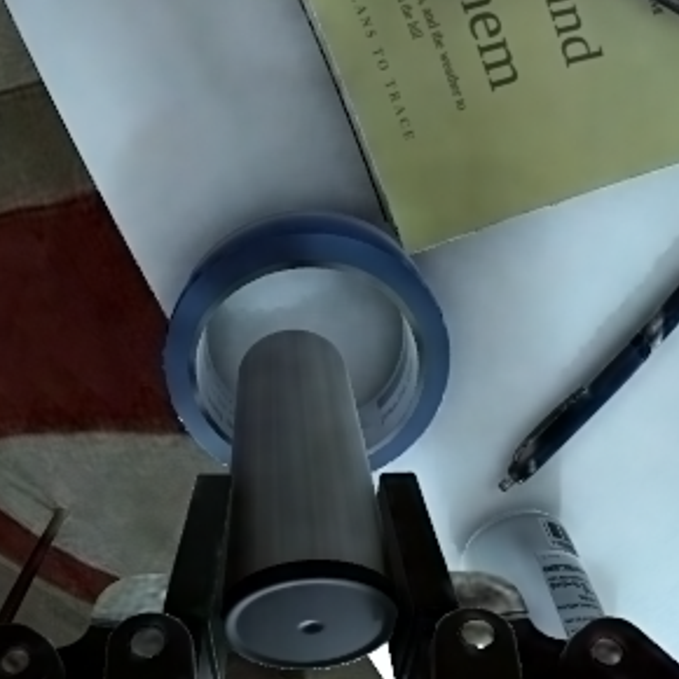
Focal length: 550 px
How far would I have to move to get from the dark cylinder near <321, 497> to the blue pen near <527, 462> in a straight line, in m? No need to be exact. Reply in plain English.
The vector from the dark cylinder near <321, 497> to the blue pen near <527, 462> has a length of 0.16 m.
At what distance from the camera does pixel <357, 307> appear, in m? No need to be exact. Reply in plain English.
Seen from the camera, pixel <357, 307> lies at a depth of 0.19 m.
distance camera pixel <38, 282>
Answer in m. No need to be exact. Reply in plain English.
In camera coordinates, pixel <38, 282> has a depth of 0.58 m.
